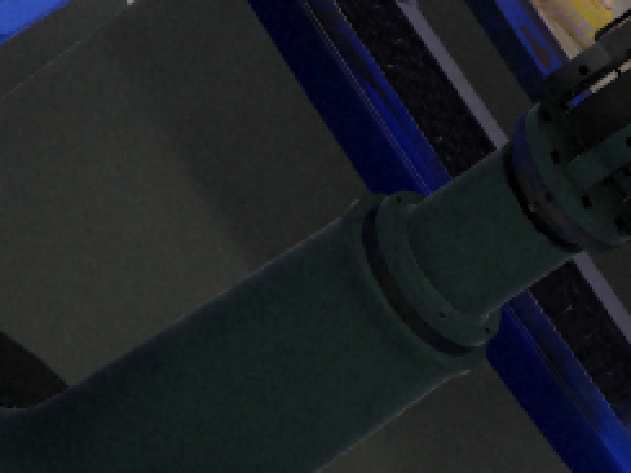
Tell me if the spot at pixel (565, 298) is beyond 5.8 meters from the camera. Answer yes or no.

No.

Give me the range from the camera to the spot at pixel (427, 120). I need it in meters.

4.32 meters.

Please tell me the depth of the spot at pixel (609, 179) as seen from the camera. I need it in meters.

3.97 meters.

